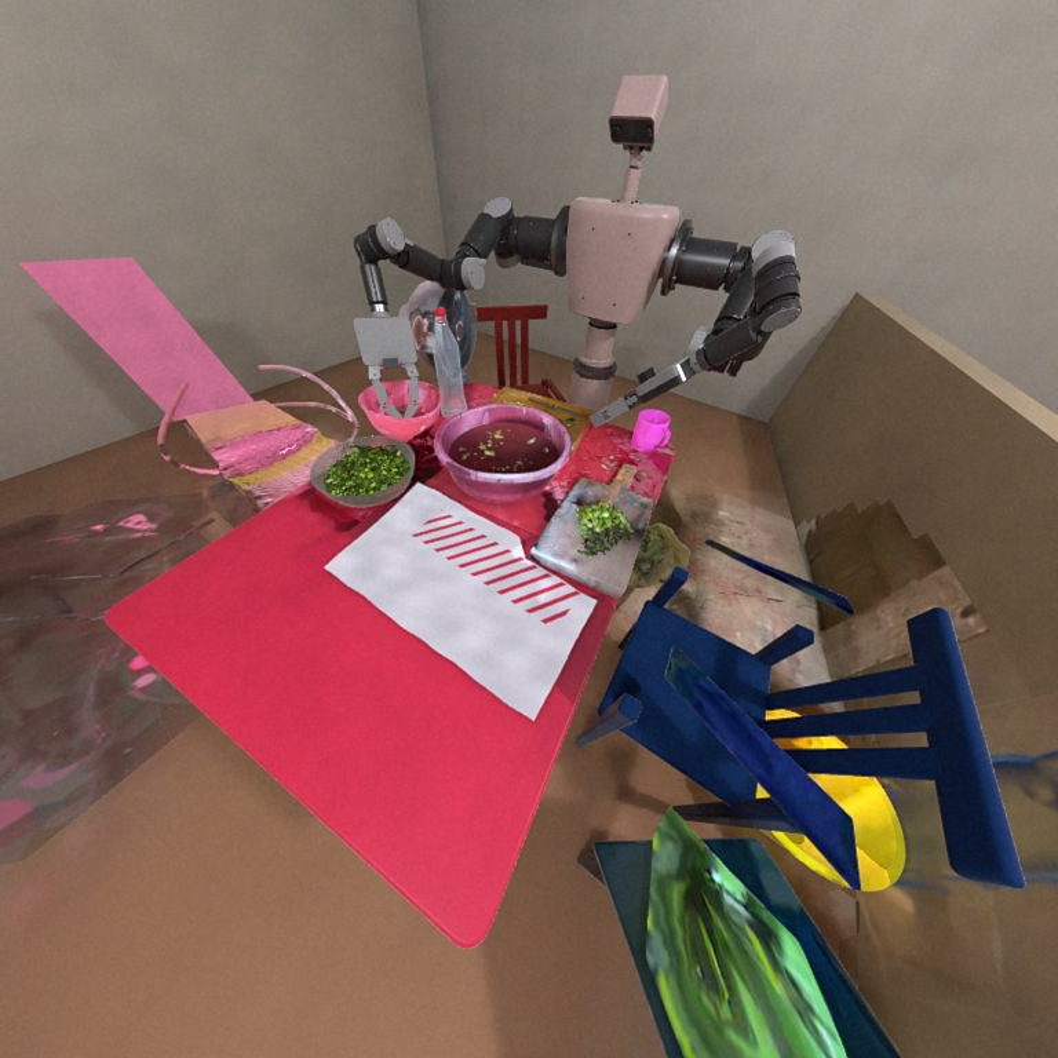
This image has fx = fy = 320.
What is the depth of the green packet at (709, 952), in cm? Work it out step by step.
Real span ~ 22.9 cm
Edge pixels: (653, 976), (780, 923)
Span in the image = sqrt((780 - 653)**2 + (976 - 923)**2) = 138 px
Depth = focal length * real span / span in the image = 320 * 22.9 / 138 = 53.1 cm
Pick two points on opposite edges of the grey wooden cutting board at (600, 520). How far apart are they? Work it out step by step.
Real span ~ 21.1 cm
Edge pixels: (562, 502), (641, 540)
Span in the image = sqrt((641 - 562)**2 + (540 - 502)**2) = 88 px
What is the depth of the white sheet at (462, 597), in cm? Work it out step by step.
Real span ~ 30.2 cm
Edge pixels: (428, 644), (511, 531)
Span in the image = sqrt((511 - 428)**2 + (644 - 531)**2) = 140 px
Depth = focal length * real span / span in the image = 320 * 30.2 / 140 = 69.0 cm
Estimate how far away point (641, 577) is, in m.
1.408
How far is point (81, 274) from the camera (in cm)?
137.4
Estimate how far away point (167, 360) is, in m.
1.533
